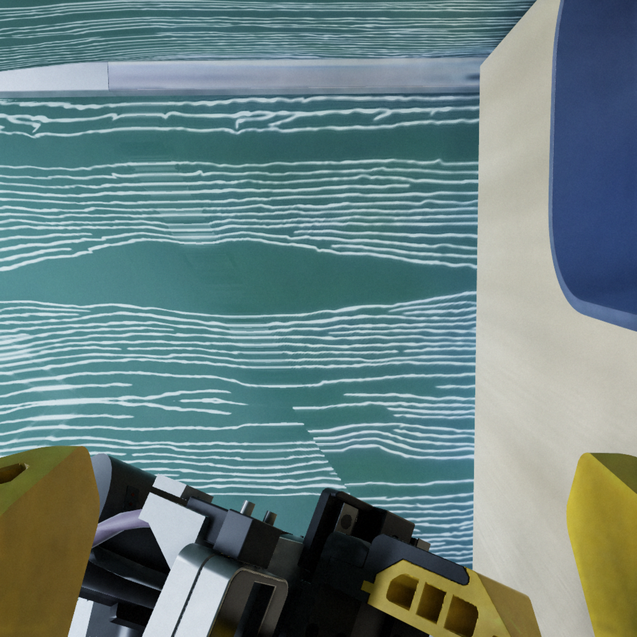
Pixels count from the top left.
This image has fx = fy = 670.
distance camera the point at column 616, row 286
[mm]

Approximately 299 mm.

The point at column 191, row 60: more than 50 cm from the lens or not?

Yes.

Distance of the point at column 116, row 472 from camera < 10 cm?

No.

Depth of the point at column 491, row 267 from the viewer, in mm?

Approximately 728 mm.

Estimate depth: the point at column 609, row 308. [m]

Approximately 0.260 m.

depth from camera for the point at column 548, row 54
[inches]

Approximately 21.0 in.

